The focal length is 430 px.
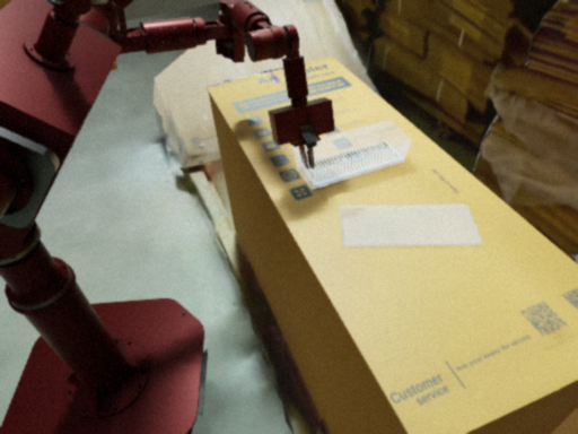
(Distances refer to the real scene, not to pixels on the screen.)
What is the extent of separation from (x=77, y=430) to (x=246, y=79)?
46.80 inches

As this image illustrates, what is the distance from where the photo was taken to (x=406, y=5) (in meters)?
2.36

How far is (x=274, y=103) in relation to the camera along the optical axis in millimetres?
1354

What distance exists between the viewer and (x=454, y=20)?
2038 millimetres

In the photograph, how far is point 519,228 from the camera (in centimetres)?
92.9

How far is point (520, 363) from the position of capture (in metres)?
0.72

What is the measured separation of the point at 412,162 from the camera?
3.644ft

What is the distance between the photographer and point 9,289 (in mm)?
969

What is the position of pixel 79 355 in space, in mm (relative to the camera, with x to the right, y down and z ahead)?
(-539, 356, 1114)

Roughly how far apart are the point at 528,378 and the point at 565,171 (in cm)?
113.6

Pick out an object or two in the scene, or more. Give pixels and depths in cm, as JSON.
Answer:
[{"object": "clear plastic cover", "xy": [428, 224], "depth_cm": 94.6}, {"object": "clear plastic tray", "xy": [366, 162], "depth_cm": 105.5}]

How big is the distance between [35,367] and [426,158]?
1.34 m

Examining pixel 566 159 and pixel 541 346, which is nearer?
pixel 541 346

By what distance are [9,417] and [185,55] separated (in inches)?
75.32

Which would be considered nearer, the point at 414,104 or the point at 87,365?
the point at 87,365

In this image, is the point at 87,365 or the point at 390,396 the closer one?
the point at 390,396

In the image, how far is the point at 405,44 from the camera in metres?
2.54

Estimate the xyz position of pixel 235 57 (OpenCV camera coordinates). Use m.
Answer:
(-0.141, -0.422, 1.142)
